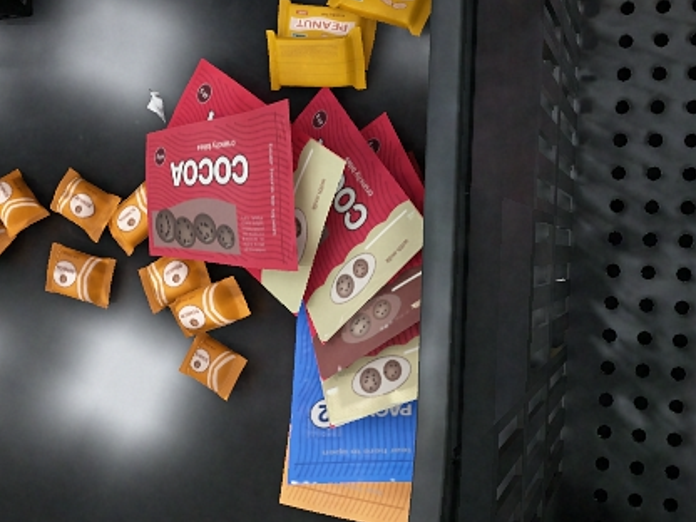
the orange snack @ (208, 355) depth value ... 59.4 cm
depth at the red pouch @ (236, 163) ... 53.9 cm
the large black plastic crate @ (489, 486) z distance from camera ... 28.2 cm
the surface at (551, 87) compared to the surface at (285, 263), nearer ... the surface at (551, 87)
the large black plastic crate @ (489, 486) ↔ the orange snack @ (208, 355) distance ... 34.7 cm
